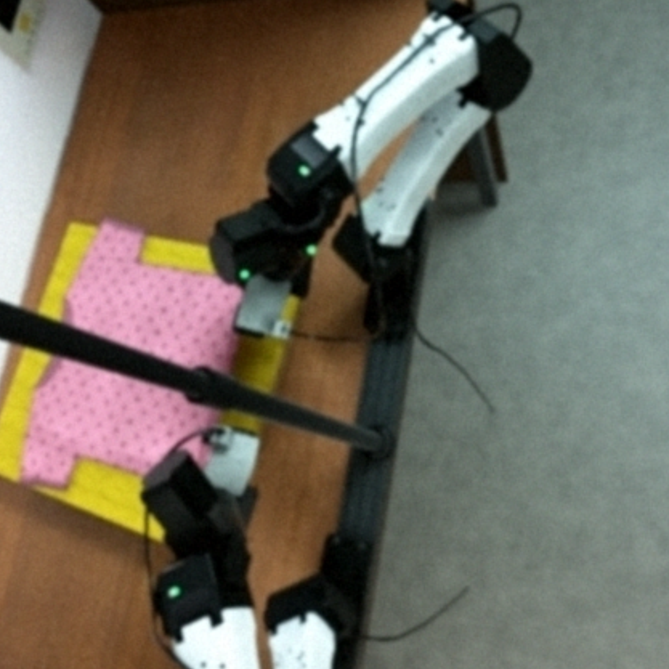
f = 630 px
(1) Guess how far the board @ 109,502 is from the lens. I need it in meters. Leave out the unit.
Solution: 0.97
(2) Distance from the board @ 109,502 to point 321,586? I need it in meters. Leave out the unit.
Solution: 0.40
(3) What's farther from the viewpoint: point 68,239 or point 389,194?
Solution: point 68,239
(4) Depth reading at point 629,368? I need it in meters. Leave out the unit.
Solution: 1.53
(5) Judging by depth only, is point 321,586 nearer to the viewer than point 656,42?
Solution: yep
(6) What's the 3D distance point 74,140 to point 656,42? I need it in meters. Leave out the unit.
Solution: 1.50
